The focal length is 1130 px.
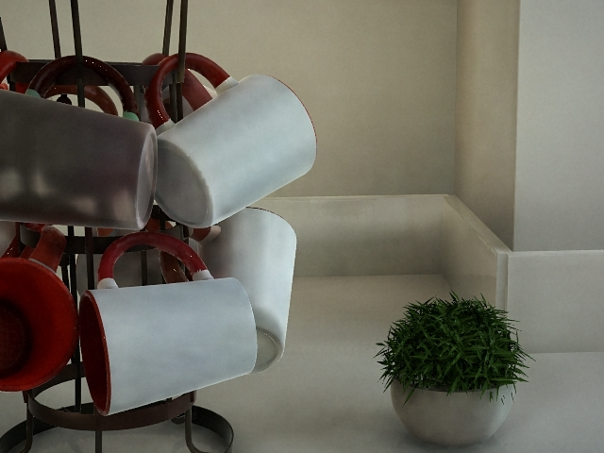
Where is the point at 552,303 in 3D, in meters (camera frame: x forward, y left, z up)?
(1.155, -0.256, -0.079)

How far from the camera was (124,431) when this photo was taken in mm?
969

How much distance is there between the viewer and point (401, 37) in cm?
144.5

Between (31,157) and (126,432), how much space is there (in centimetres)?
33.9

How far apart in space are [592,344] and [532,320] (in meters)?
0.07

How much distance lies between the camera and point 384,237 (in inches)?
58.14

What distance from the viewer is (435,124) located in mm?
1470

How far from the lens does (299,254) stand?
1.48 meters

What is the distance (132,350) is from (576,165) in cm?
58.1

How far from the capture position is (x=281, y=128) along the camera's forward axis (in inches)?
31.78

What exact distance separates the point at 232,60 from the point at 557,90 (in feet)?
1.54

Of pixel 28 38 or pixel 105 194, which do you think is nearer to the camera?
pixel 105 194

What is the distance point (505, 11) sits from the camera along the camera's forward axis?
1171 millimetres

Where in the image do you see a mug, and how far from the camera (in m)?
(61, 175), 0.712 m

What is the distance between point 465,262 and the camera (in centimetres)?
131.9

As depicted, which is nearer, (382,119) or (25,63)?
(25,63)

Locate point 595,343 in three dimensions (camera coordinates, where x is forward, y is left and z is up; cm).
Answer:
(116.5, -30.2, -12.1)

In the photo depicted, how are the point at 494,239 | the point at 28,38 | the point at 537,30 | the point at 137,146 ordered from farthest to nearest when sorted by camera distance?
1. the point at 28,38
2. the point at 494,239
3. the point at 537,30
4. the point at 137,146

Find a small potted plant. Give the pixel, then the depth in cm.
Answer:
(459, 349), 90.1 cm
